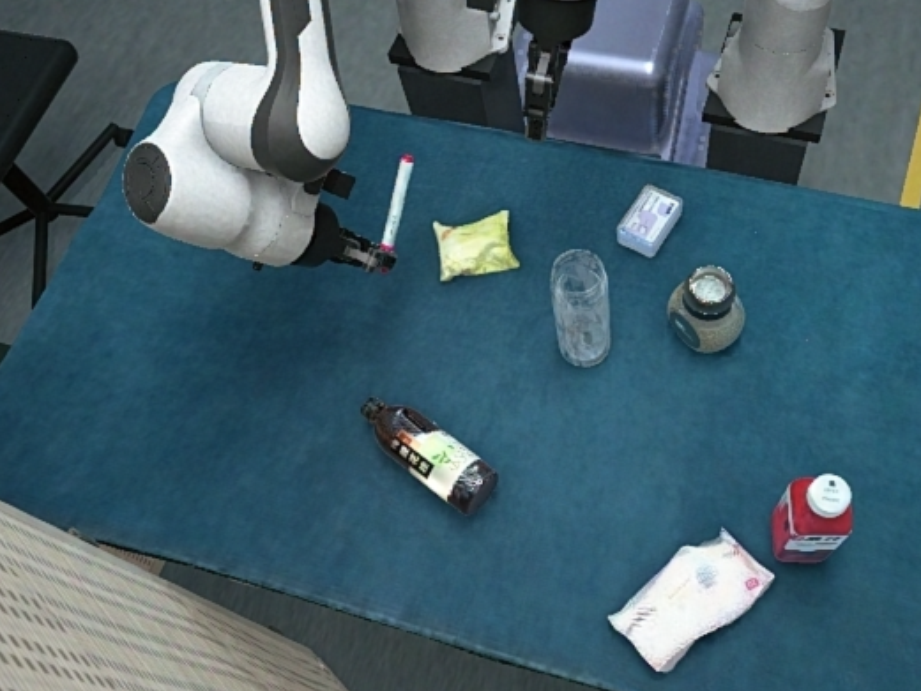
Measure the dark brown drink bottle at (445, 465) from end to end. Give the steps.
Actual size ≈ 18.4 cm
Edges: (373, 408), (487, 498)
Size in the image = sqrt((487 - 373)^2 + (498 - 408)^2) = 145 px
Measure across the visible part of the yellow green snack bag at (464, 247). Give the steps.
Actual size ≈ 9.2 cm
Edges: (440, 251), (507, 240)
Size in the image = sqrt((507 - 440)^2 + (251 - 240)^2) = 68 px
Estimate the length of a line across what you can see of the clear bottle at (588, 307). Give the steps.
Actual size ≈ 6.6 cm
Edges: (553, 310), (609, 306)
Size in the image = sqrt((609 - 553)^2 + (310 - 306)^2) = 56 px
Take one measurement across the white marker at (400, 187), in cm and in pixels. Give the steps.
Actual size ≈ 11.1 cm
Edges: (387, 245), (408, 155)
Size in the image = sqrt((408 - 387)^2 + (245 - 155)^2) = 92 px
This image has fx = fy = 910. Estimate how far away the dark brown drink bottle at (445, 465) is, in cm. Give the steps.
Depth = focal length * actual size / size in the image = 910 * 18.4 / 145 = 115.5 cm
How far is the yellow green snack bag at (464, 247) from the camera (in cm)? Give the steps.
Depth = focal length * actual size / size in the image = 910 * 9.2 / 68 = 123.1 cm
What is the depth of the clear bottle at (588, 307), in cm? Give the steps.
Depth = focal length * actual size / size in the image = 910 * 6.6 / 56 = 107.2 cm
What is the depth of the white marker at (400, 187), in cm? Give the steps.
Depth = focal length * actual size / size in the image = 910 * 11.1 / 92 = 109.8 cm
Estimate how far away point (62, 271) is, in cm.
132.1
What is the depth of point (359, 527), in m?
1.11
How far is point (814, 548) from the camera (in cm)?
97.9
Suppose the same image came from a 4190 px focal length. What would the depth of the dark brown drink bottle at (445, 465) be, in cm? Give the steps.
Depth = focal length * actual size / size in the image = 4190 * 18.4 / 145 = 531.7 cm
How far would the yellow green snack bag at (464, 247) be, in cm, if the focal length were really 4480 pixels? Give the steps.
Depth = focal length * actual size / size in the image = 4480 * 9.2 / 68 = 606.1 cm
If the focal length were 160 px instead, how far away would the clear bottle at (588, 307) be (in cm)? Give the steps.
Depth = focal length * actual size / size in the image = 160 * 6.6 / 56 = 18.9 cm
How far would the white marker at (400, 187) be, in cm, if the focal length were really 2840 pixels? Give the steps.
Depth = focal length * actual size / size in the image = 2840 * 11.1 / 92 = 342.7 cm
